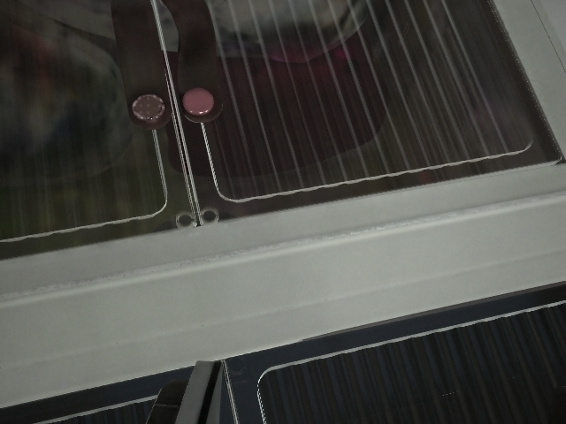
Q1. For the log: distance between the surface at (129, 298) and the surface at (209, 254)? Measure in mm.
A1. 39

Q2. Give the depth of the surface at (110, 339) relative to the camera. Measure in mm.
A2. 244

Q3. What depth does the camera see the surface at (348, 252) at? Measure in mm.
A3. 273

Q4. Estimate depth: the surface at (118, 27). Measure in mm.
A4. 287

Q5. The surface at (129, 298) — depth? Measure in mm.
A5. 252

